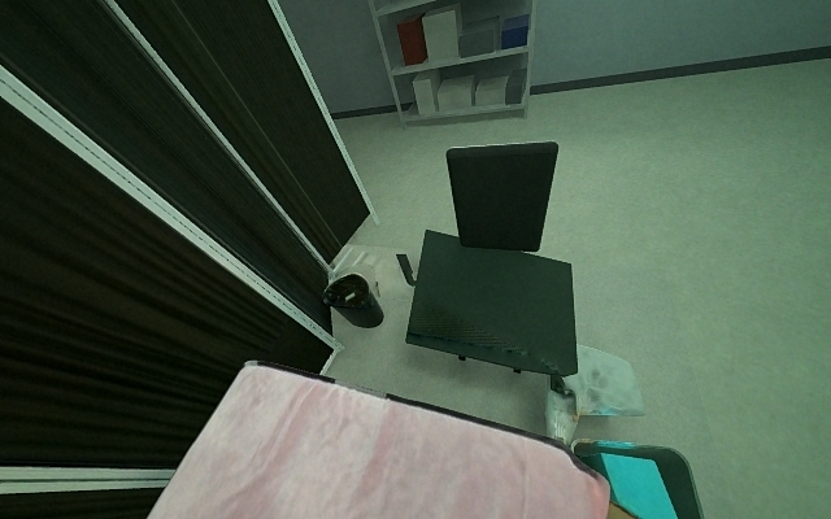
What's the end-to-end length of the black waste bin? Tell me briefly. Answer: Somewhere around 336 mm.
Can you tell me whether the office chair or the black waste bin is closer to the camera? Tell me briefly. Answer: Should be the office chair.
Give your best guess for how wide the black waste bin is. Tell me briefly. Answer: Somewhere near 193 mm.
